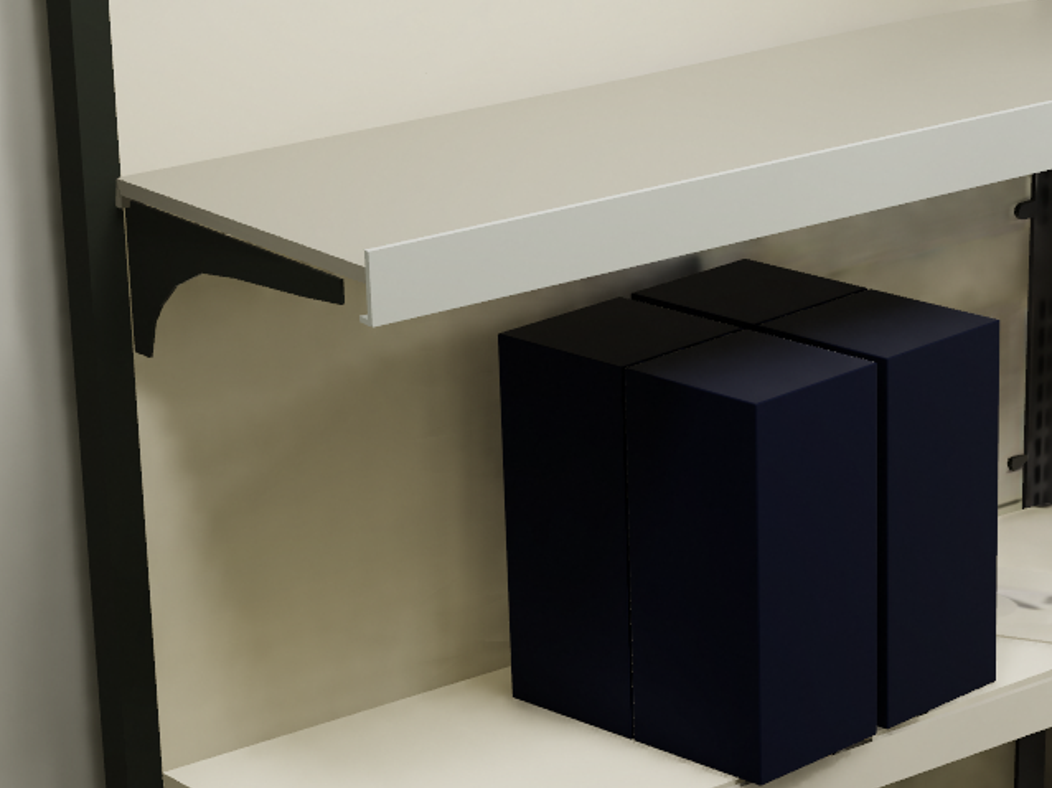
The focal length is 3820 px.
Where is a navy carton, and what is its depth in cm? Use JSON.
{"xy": [760, 515], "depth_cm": 273.1}
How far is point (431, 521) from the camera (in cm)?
295.1
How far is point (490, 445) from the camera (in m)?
2.968
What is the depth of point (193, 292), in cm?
274.4
